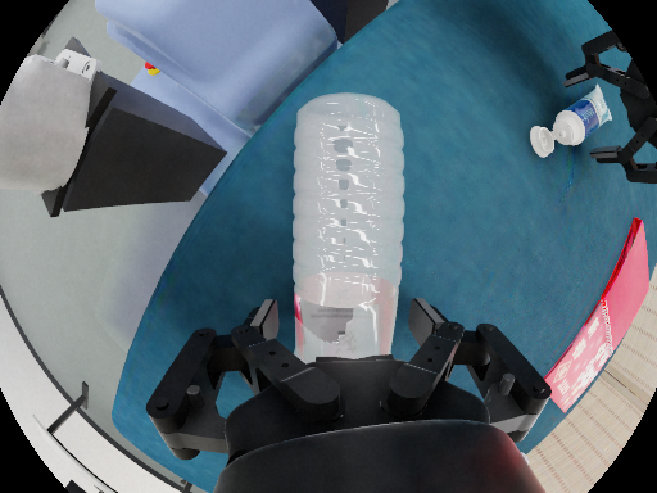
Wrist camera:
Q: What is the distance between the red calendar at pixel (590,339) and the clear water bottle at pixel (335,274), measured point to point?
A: 41.5 cm
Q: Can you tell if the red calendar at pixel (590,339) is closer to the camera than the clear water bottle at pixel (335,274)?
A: no
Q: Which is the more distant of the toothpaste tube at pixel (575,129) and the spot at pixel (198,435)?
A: the toothpaste tube at pixel (575,129)
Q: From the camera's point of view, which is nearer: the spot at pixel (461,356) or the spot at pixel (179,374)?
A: the spot at pixel (179,374)
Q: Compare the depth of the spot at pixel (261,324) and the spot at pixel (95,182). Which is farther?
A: the spot at pixel (95,182)
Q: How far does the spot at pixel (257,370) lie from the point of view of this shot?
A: 8.4 cm
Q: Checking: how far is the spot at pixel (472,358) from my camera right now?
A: 9.9 cm
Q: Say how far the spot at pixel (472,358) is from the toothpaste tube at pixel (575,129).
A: 21.9 cm
